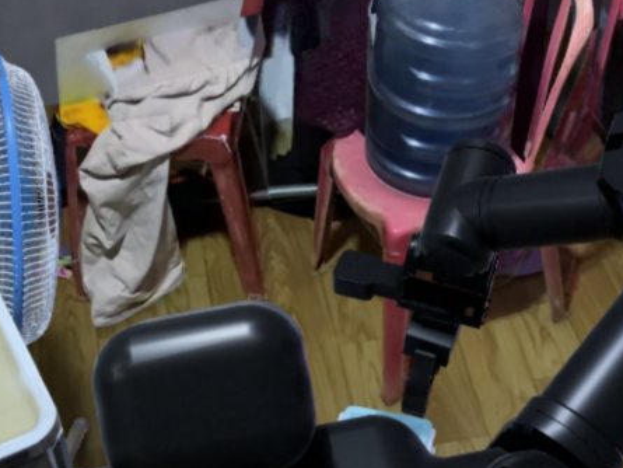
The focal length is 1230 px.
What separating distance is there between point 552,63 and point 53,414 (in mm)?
1307

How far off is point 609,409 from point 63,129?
5.701 feet

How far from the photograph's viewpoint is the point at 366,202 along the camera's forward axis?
91.01 inches

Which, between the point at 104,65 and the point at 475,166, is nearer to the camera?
the point at 475,166

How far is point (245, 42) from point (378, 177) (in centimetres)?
36.8

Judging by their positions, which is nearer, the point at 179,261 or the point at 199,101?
the point at 199,101

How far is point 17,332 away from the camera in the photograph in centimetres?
135.9

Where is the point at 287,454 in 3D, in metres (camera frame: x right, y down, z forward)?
(-0.016, 0.150, 0.836)

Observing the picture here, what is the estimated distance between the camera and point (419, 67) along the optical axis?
2123 mm

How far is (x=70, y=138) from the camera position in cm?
249.5

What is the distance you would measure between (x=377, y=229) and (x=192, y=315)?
1.429 m

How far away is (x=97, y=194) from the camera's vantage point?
2501 mm

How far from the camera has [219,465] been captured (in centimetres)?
83.0

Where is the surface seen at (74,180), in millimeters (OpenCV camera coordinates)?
(-505, -115, 2649)

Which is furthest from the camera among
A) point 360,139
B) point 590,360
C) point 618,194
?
point 360,139

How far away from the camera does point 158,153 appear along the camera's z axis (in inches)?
95.03

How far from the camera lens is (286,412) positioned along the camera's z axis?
0.829m
